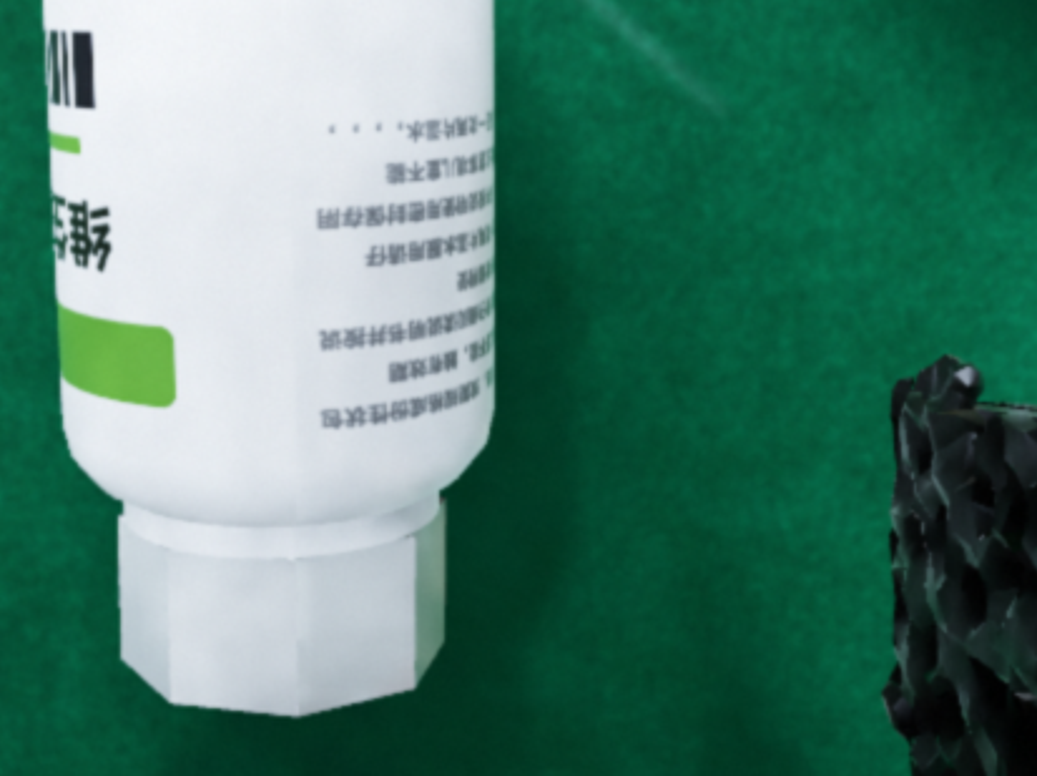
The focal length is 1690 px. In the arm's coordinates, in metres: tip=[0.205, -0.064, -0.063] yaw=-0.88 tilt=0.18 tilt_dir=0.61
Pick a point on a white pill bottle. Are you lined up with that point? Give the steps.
White pill bottle: pixel (232, 192)
Spot straight below the gripper: (368, 427)
Offset right in the image ≈ -0.009 m
Offset up in the image ≈ 0.016 m
Image right, in the arm's axes = (cos(yaw), sin(yaw)) = (cos(-0.88), sin(-0.88)) = (0.637, -0.771)
Image up, in the arm's axes = (-sin(yaw), cos(yaw)) = (0.771, 0.637)
Move = offset right × image right + offset up × image up = -0.009 × (0.637, -0.771) + 0.016 × (0.771, 0.637) = (0.007, 0.017) m
New position = tip + move = (0.205, -0.064) + (0.007, 0.017) = (0.212, -0.047) m
Distance to move = √(0.007² + 0.017²) = 0.018 m
Lined up (within 0.02 m)? 0.018 < 0.02, so yes
